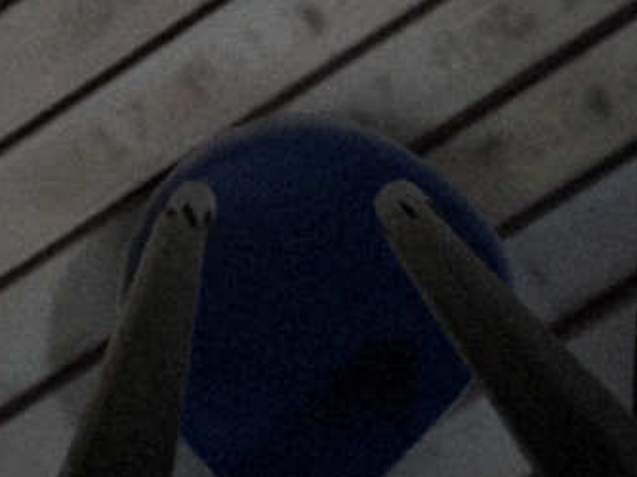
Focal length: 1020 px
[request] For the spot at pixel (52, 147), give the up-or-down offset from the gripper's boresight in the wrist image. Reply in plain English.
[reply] Seen from the wrist camera, the spot at pixel (52, 147) sits off the gripper axis vertically, at 1.3 cm up.
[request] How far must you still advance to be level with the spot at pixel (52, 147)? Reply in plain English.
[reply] In the pointing direction, the distance still to close between the jaws and the spot at pixel (52, 147) is 6.1 cm.
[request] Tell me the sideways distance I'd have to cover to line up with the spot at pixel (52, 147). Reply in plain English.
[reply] Taken left-right from the claw, the spot at pixel (52, 147) is located 3.8 cm left.
